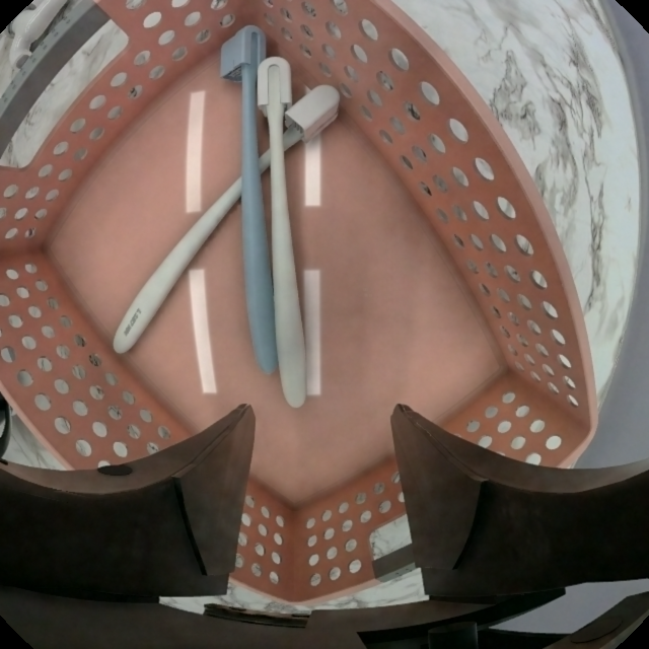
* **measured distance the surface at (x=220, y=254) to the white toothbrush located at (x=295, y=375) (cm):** 7.6
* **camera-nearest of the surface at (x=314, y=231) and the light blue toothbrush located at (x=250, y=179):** light blue toothbrush located at (x=250, y=179)
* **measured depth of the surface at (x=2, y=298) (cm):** 14.2
